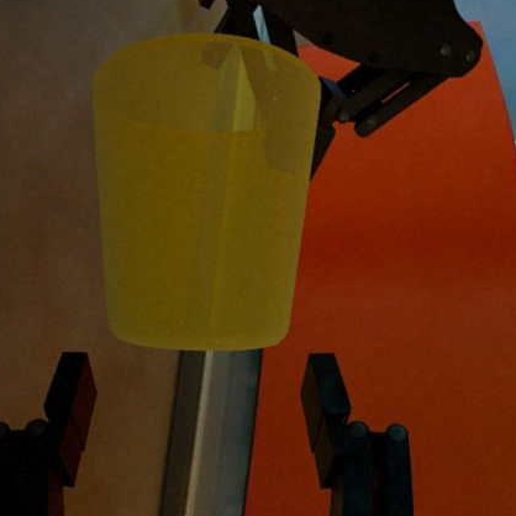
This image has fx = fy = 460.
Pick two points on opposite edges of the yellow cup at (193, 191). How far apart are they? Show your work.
Physical size ≈ 5.8 cm
Opposite edges: (99, 191), (307, 191)
Size in the image = 307 − 99 = 208 px
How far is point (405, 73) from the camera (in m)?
0.13
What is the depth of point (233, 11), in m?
0.12
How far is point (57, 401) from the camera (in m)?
0.11
